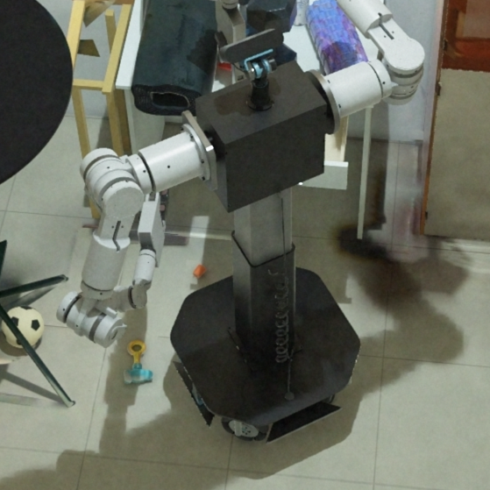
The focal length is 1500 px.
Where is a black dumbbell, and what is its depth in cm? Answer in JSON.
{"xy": [280, 10], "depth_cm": 429.3}
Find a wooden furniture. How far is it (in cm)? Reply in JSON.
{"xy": [427, 148], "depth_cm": 490.1}
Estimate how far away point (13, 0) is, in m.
4.765
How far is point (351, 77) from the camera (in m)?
3.823
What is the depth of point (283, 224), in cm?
402.0
